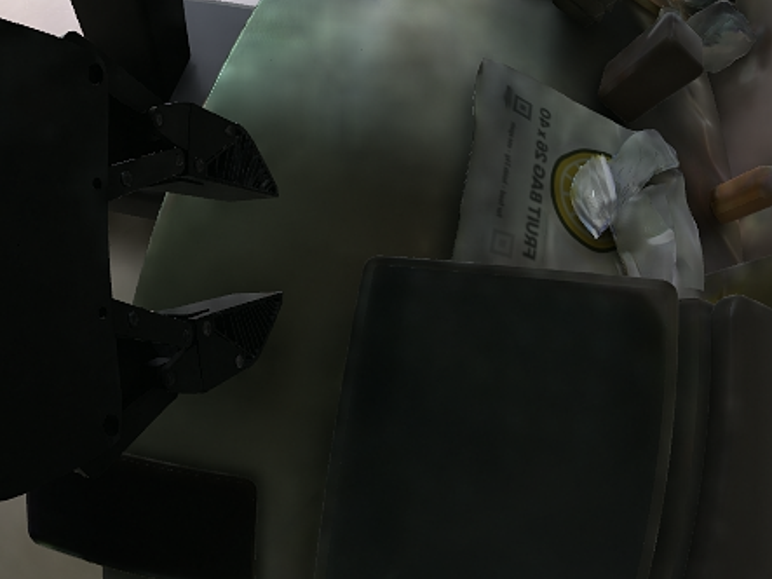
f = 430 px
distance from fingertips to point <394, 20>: 11 in.
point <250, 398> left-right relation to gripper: Left.
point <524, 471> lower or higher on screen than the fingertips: Lower.
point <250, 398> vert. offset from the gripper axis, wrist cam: Down 3 in.
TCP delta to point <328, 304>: Right 0 in / down 1 in / forward 3 in.
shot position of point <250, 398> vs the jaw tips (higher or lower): Lower.
